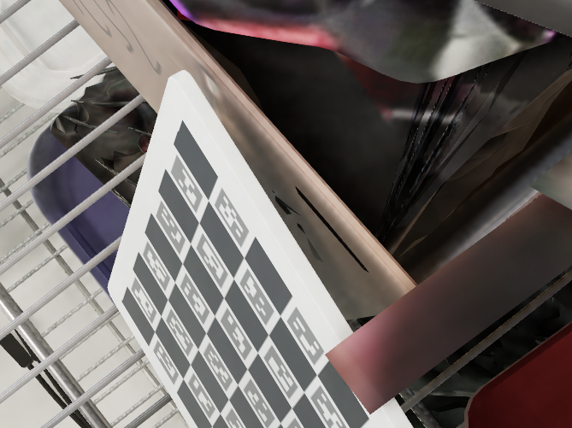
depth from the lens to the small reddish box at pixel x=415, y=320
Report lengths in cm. 50.6
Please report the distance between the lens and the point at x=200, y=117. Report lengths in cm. 52.3
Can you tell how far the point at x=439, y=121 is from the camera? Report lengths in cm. 57.2
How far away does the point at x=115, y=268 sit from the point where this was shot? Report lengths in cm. 68.8
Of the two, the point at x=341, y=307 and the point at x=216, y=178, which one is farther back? point at x=341, y=307
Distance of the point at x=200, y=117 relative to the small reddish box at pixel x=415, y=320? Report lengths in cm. 8.3
